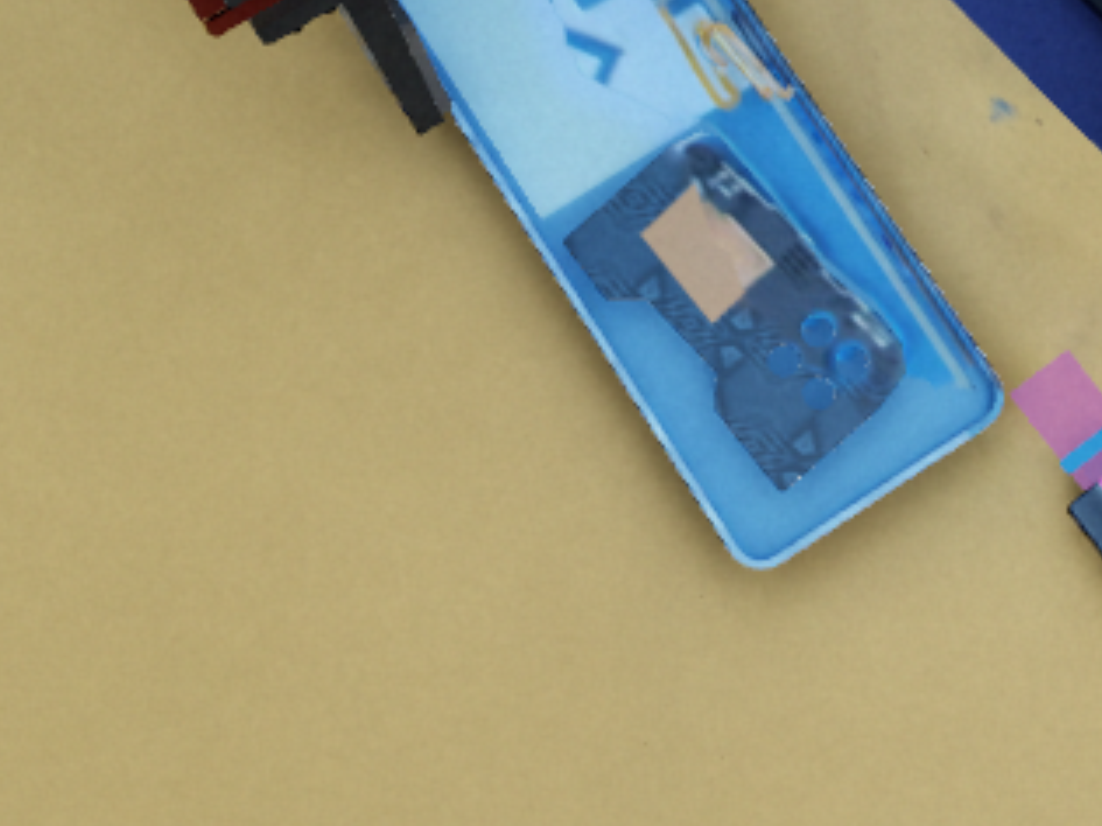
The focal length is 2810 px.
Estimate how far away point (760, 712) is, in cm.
63.0
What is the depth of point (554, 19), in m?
0.66
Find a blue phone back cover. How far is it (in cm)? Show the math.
Pixel: (648, 61)
Edge pixels: (560, 283), (821, 111)
Apparent size = √((821 - 560)² + (283 - 111)²) = 313 px
Real size ≈ 7.2 cm
Distance = focal length · real size / apparent size = 2810 · 7.2 / 313 = 64.6 cm
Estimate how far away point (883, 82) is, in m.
0.67
